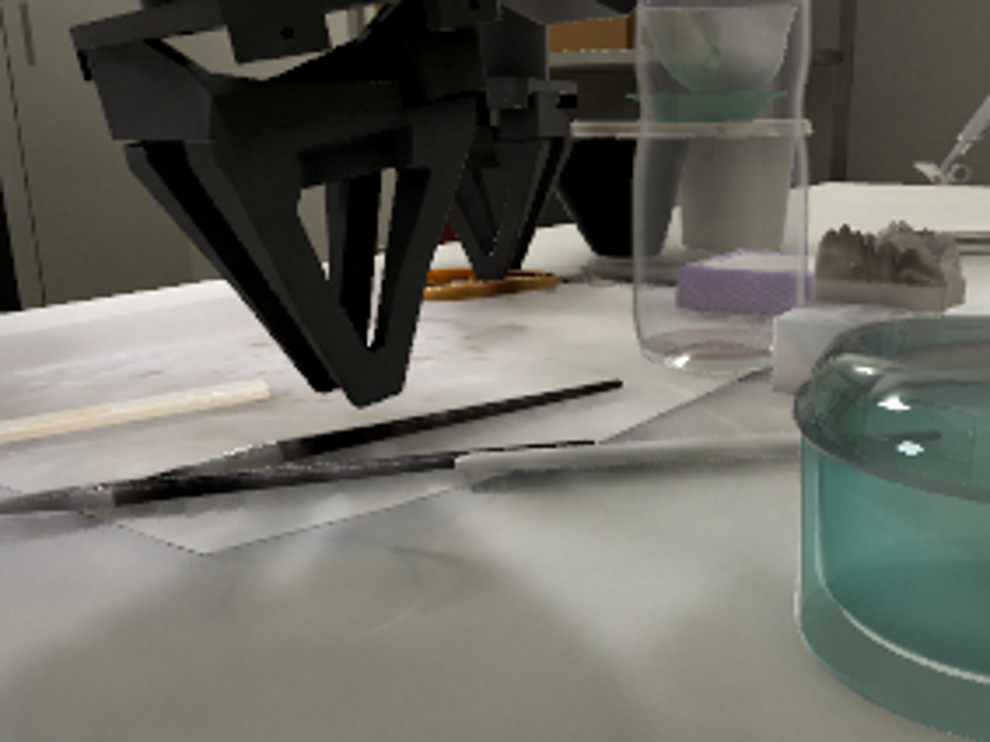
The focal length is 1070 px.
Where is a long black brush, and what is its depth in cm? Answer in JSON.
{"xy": [124, 495], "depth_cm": 25.1}
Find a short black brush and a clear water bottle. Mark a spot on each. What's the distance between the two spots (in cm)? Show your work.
Short black brush: pixel (229, 460), depth ≈ 27.2 cm
Clear water bottle: pixel (718, 190), depth ≈ 35.2 cm
Gap across the image ≈ 16.1 cm
Depth gap = 35.2 - 27.2 = 8.0 cm
Total distance = sqrt(gap across the image^2 + depth gap^2) = sqrt(16.1^2 + 8.0^2) = 18.0 cm
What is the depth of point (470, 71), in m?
0.249
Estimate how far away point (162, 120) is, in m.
0.245
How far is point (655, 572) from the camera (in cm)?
21.8
